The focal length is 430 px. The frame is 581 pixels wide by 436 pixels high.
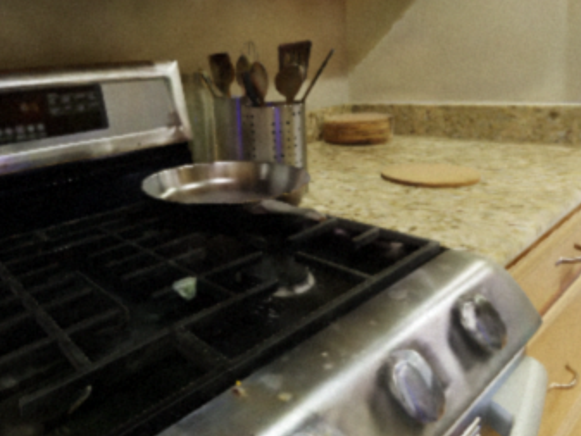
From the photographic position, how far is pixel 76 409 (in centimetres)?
36.7

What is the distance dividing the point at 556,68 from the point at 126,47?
3.311 feet

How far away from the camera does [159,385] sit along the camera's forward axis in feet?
1.336

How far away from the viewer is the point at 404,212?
0.791m

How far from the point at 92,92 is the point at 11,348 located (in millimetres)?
429

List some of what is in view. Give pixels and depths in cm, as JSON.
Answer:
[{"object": "round trivet", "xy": [419, 171], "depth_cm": 100.2}, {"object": "silver frying pan", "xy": [221, 188], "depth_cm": 82.4}]

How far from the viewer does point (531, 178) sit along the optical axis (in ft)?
3.211

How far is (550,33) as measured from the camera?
1215 mm

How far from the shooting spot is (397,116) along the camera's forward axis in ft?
4.805

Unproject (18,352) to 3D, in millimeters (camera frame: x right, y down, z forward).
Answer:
(-233, 119, 344)

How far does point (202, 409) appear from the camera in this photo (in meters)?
0.330

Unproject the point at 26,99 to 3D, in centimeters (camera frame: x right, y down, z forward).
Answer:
(-40.9, -18.1, 57.4)

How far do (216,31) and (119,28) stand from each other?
0.942 ft

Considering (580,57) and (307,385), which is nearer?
(307,385)

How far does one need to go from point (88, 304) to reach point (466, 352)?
380mm

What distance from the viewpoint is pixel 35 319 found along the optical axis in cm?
40.7
